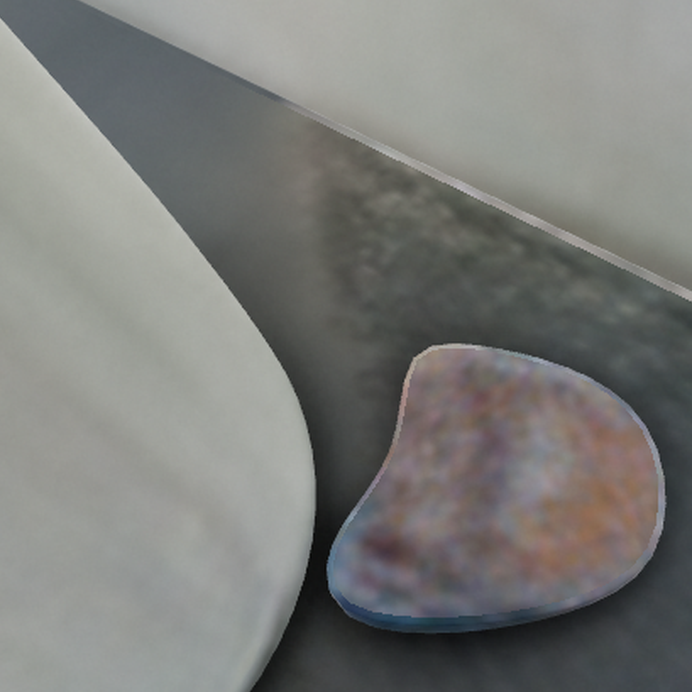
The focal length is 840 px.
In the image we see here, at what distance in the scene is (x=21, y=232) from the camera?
8.3 cm

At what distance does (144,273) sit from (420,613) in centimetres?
7.6

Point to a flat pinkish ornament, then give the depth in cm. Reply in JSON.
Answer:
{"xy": [474, 549], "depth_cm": 15.0}

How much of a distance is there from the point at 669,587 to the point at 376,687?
54 millimetres

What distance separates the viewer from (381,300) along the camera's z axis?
0.608ft

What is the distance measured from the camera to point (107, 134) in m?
0.222

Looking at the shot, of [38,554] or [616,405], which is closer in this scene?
[38,554]

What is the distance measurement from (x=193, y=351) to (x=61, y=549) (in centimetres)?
3.1

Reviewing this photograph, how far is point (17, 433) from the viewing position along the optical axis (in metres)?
0.084

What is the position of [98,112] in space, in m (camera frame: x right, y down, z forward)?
(-0.066, -0.063, 0.227)

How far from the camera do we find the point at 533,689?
0.467 feet

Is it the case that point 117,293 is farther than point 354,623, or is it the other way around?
point 354,623

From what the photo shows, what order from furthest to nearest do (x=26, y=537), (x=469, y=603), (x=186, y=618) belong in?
(x=469, y=603), (x=186, y=618), (x=26, y=537)

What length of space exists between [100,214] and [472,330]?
0.098 meters

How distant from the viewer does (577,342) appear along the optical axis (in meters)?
0.174

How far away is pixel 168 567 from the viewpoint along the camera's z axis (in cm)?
11.0

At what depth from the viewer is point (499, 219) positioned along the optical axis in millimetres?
192

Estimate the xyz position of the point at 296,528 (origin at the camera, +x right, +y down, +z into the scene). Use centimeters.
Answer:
(-0.8, 3.1, 14.7)
